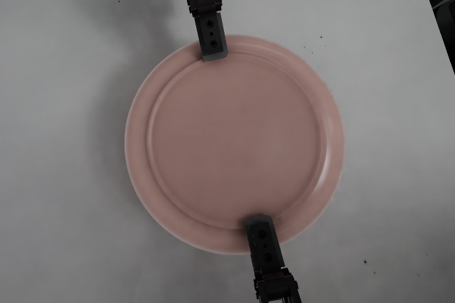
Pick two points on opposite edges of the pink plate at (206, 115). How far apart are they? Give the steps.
Actual span ≈ 18.7 cm
Edges: (128, 172), (341, 115)
Span in the image = √((341 − 128)² + (172 − 115)²) = 220 px
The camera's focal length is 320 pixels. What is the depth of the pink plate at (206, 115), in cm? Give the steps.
Depth = focal length × actual span ÷ span in the image = 320 × 18.7 ÷ 220 = 27.2 cm
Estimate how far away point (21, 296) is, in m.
0.378
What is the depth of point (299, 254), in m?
0.359
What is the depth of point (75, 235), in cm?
38.2
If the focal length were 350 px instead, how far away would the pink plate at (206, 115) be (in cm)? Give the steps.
Depth = focal length × actual span ÷ span in the image = 350 × 18.7 ÷ 220 = 29.8 cm
